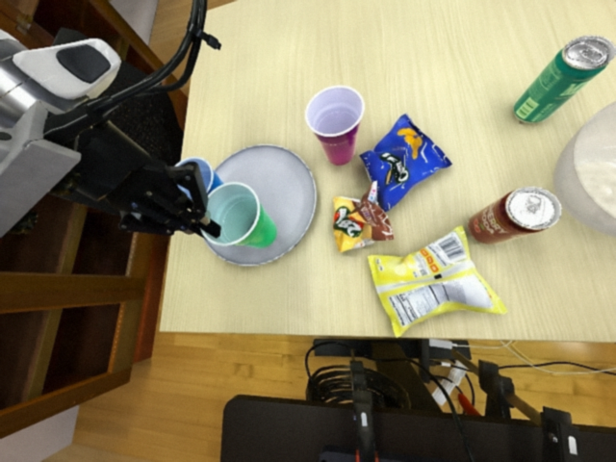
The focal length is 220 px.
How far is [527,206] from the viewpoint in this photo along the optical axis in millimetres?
262

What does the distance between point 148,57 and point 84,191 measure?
1.575 m

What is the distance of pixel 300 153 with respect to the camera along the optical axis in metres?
0.471

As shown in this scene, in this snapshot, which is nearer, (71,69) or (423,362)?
(71,69)

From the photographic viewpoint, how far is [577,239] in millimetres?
327

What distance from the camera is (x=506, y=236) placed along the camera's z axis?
0.291 metres

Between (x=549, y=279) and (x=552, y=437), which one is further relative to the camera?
(x=549, y=279)

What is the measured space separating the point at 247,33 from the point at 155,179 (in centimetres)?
60.9

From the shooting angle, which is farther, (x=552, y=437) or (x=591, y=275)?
(x=591, y=275)

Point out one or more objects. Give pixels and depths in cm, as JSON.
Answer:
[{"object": "purple plastic cup", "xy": [338, 141], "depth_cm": 34.9}, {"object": "blue snack bag", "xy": [403, 144], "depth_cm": 36.9}, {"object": "yellow snack bag", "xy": [435, 267], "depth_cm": 32.5}, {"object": "red soft drink can", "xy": [510, 208], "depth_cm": 26.7}, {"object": "green drink can", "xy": [561, 89], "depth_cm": 31.0}, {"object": "green plastic cup", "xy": [241, 200], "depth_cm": 35.1}]

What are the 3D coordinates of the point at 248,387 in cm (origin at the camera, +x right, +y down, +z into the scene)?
(-28.9, 76.2, 105.9)

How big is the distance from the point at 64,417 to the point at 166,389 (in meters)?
0.597

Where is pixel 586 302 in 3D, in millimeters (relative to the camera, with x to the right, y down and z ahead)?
(395, 102, 308)

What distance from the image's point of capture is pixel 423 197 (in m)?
0.391

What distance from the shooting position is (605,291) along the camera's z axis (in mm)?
306

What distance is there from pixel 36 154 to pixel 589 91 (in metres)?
0.704

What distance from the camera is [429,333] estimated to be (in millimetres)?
342

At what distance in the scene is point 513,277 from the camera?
33.4cm
